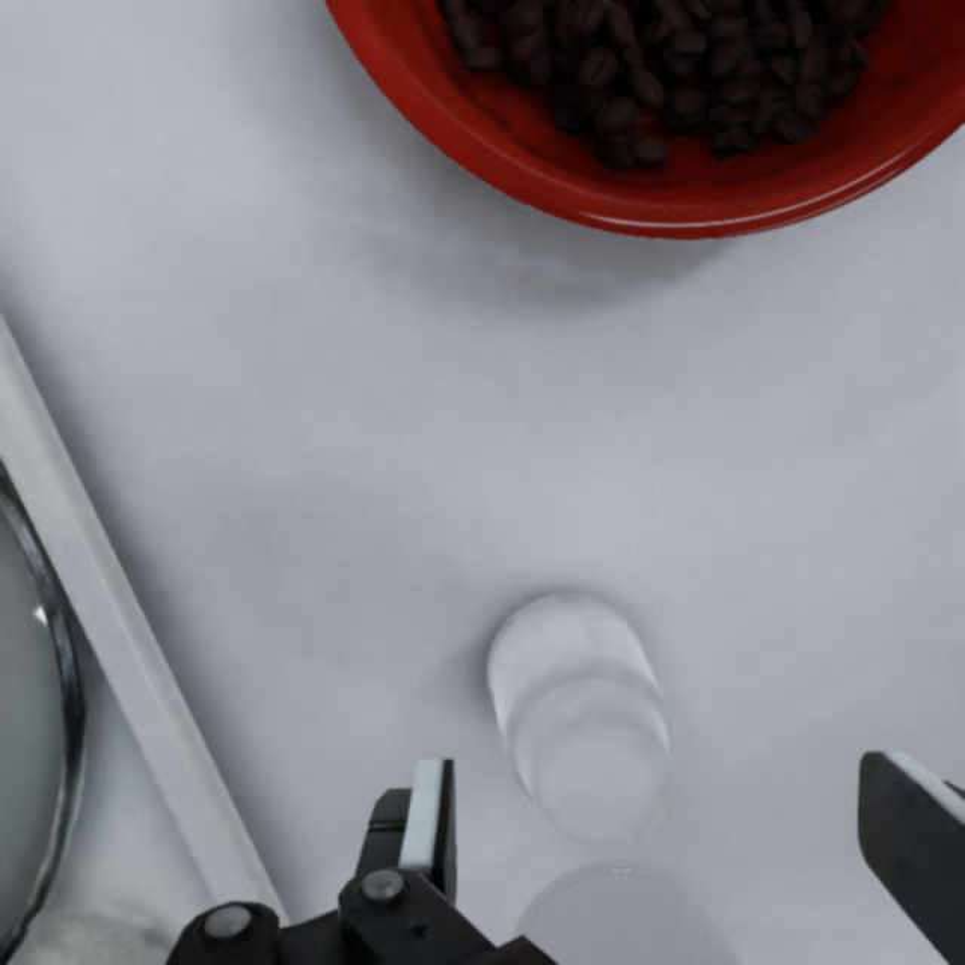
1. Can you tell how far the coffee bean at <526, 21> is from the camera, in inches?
7
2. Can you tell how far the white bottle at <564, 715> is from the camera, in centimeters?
17
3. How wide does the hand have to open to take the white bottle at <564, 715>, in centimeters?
4
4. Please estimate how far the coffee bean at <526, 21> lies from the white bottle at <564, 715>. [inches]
6
